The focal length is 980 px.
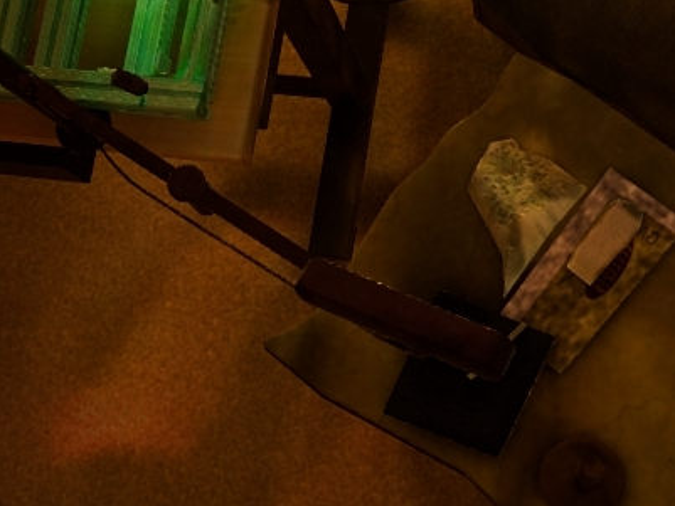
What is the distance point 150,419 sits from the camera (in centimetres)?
188.3

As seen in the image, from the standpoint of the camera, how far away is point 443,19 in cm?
195.1

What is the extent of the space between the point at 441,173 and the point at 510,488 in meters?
0.40

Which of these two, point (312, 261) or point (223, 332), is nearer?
point (312, 261)

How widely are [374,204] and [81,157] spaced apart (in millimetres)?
545

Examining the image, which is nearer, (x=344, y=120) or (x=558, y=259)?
(x=558, y=259)

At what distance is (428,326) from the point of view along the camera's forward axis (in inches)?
27.94

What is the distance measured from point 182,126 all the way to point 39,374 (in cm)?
93.6

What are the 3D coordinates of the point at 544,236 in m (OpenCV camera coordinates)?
(0.256, -0.021, 1.202)

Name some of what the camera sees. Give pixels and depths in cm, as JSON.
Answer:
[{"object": "crumpled off-white sheet", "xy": [522, 182], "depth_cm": 120.9}, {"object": "brown stand", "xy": [595, 481], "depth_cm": 107.8}, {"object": "flat rectangular slab", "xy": [552, 311], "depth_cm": 117.4}, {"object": "curved paper", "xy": [615, 226], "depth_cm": 118.1}]

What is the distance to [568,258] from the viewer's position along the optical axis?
1.19 metres

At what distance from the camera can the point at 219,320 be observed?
1901mm

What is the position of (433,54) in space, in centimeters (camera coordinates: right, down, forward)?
(19.0, -39.0, 193.8)

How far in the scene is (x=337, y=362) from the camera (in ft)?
4.02

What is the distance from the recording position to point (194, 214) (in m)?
1.96

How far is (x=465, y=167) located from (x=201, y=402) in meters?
0.85

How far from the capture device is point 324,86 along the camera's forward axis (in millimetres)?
1692

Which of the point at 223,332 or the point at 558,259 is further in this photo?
the point at 223,332
